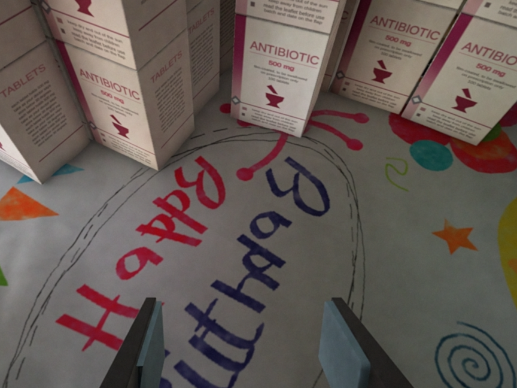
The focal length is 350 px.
my fingertips and the box at (279,78): how far apart? In centimeters, please. -> 20.9 cm.
Q: fingertip offset to pixel (266,58) in gripper frame? In centimeters, please. -> Right: 2.7 cm; up: 12.5 cm; forward: 16.8 cm.
How far does pixel (400,44) sit to either side of the jaws? In centimeters, please. -> Right: 13.8 cm.
Tool tip moves 38 cm along its heading. Still short of pixel (400,44) afterwards? True or false? -> False.
wrist cam: pixel (400,44) above or below the jaws' center line, how far
In centimeters, please. -> Up: 13.8 cm.
